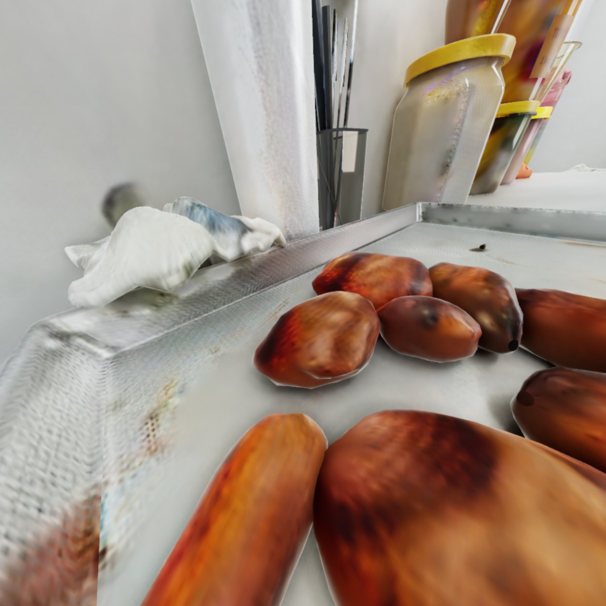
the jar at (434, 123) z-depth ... 25.6 cm
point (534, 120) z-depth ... 40.9 cm
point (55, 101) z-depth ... 12.7 cm
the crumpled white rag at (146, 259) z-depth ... 9.3 cm
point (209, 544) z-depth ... 3.3 cm
